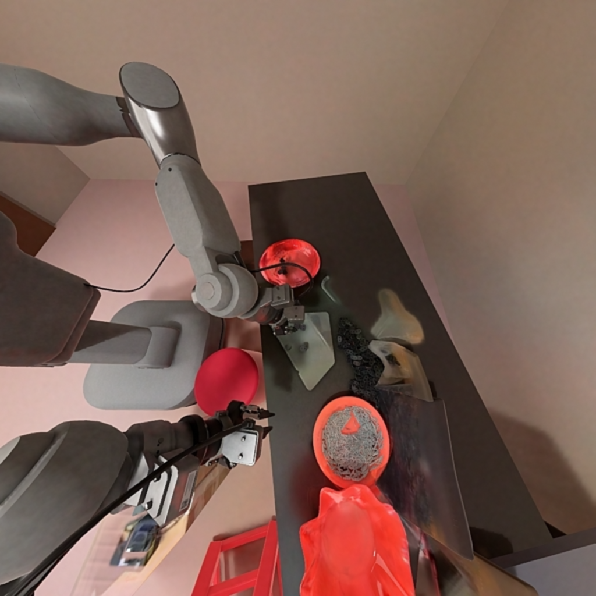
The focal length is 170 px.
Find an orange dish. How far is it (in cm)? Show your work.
Position in the image: (342, 402)
Edge pixels: (313, 442), (389, 442)
Size in the image = 389 − 313 = 76 px
Real size ≈ 19.7 cm
Depth = focal length × real size ÷ size in the image = 170 × 19.7 ÷ 76 = 44.1 cm
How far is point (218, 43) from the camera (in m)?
1.066
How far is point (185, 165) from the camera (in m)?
0.287
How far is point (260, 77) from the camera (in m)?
1.181
